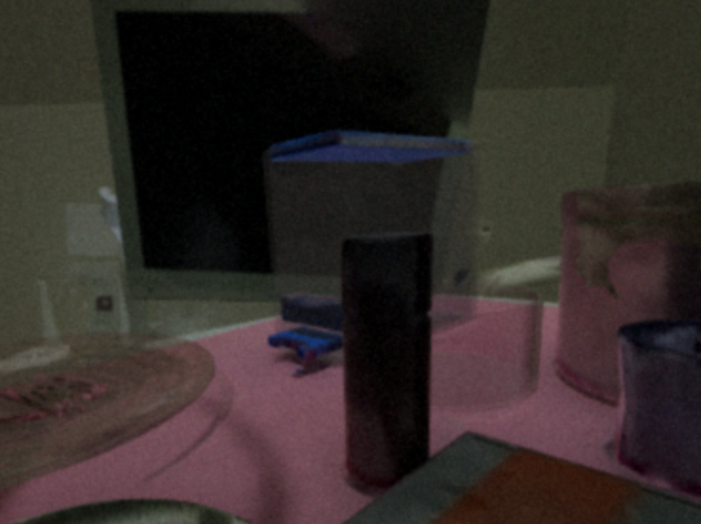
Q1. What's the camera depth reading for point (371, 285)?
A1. 9.2 centimetres

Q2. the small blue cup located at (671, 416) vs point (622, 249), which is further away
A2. Point (622, 249)

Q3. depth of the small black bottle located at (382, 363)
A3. 9.3 centimetres

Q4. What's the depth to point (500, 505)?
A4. 8.2 centimetres

